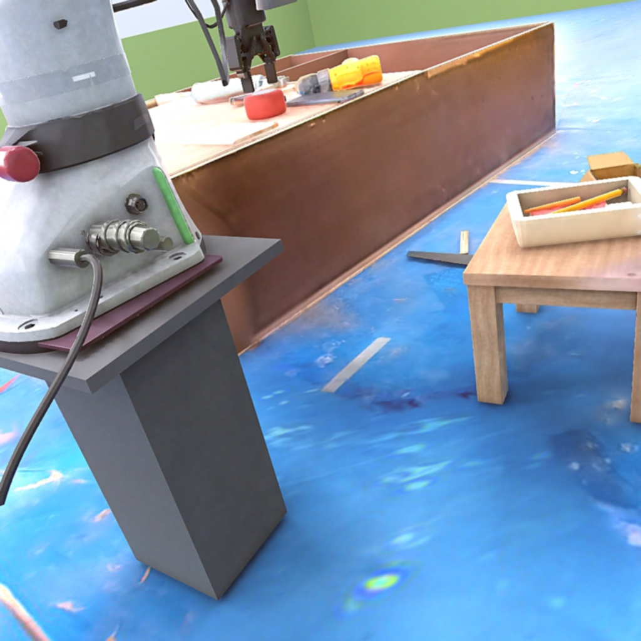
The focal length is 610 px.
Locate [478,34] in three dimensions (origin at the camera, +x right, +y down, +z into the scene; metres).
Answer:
(0.492, -0.889, 1.883)

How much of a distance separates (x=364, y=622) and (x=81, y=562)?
14.24 inches

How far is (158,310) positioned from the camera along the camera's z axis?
493 mm

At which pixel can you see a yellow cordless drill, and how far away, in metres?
[349, 76], 1.282 metres

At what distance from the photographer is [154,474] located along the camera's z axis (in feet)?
1.843

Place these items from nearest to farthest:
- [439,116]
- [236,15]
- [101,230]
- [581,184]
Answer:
1. [101,230]
2. [581,184]
3. [236,15]
4. [439,116]

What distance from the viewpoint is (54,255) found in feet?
1.508

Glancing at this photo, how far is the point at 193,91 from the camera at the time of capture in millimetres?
1573

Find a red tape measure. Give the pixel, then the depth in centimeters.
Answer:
(267, 106), 118.6 centimeters

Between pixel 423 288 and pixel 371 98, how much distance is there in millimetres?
402

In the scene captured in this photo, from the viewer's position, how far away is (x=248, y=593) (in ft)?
2.121

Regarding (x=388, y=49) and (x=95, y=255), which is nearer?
(x=95, y=255)

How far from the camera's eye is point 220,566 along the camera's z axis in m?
0.636

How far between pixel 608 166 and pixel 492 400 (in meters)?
0.708

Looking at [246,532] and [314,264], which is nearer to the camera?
[246,532]

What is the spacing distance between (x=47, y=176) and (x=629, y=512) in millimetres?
648

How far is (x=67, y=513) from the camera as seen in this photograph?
2.672 feet

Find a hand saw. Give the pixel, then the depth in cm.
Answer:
[446, 258], 124.1 cm

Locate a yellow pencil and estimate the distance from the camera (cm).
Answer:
[608, 197], 78.5 cm

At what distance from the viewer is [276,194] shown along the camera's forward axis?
3.569ft

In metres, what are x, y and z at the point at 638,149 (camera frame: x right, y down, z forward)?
(0.847, -0.457, 1.614)
